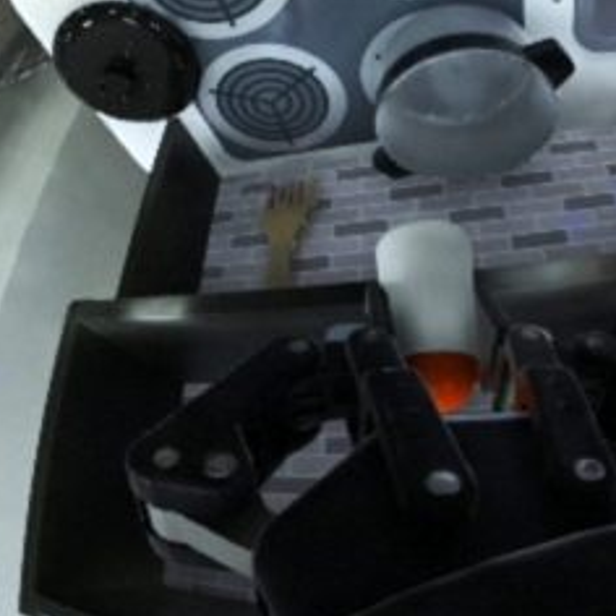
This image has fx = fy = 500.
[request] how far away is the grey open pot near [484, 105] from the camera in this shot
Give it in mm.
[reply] 349 millimetres
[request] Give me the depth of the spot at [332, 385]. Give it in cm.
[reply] 12.4 centimetres
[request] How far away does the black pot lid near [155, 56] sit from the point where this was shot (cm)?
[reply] 30.9 centimetres
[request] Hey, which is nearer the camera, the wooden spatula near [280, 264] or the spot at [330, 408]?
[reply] The spot at [330, 408]
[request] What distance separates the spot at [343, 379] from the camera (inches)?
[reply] 4.9 inches
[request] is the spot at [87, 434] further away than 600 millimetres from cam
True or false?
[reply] False
